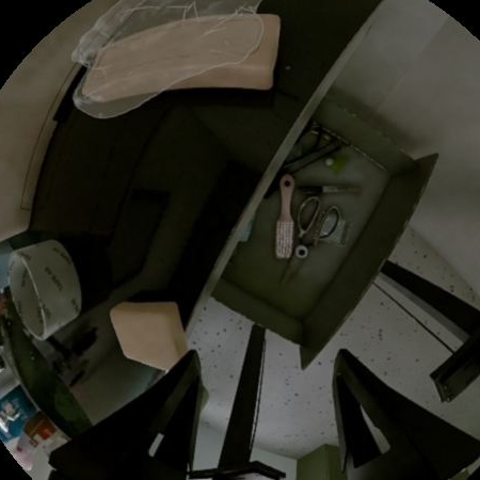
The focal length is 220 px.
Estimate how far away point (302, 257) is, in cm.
40.2
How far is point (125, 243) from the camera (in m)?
0.127
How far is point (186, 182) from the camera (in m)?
0.115
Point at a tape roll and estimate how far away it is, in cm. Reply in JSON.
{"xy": [51, 303], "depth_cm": 10.6}
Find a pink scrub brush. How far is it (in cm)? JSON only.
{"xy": [286, 225], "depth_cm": 39.6}
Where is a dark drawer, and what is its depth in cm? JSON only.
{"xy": [380, 203], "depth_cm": 36.5}
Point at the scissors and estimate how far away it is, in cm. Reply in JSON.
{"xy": [297, 258], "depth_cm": 40.8}
